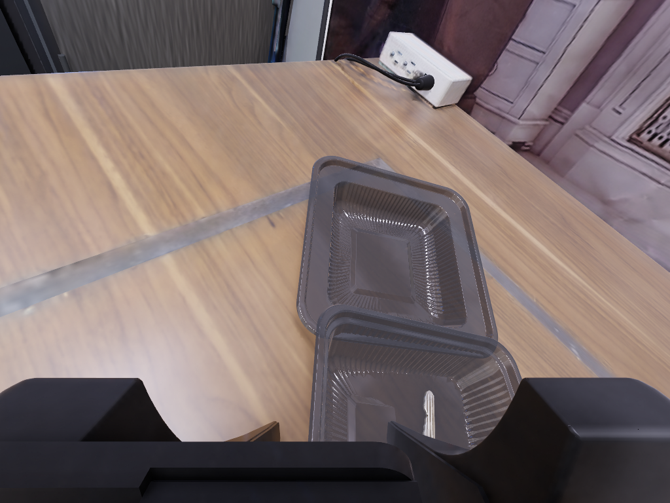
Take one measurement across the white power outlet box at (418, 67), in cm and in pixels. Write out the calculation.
Actual size ≈ 15.4 cm
Opposite edges: (385, 42), (460, 98)
Size in pixels = √((460 − 385)² + (98 − 42)²) = 94 px
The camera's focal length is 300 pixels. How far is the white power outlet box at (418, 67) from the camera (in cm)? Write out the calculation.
Depth = focal length × actual size / size in pixels = 300 × 15.4 / 94 = 49.1 cm
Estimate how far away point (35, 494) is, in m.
0.03
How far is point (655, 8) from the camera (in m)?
0.33
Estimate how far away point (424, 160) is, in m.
0.38
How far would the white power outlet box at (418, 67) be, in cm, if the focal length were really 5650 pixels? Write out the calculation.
Depth = focal length × actual size / size in pixels = 5650 × 15.4 / 94 = 925.6 cm
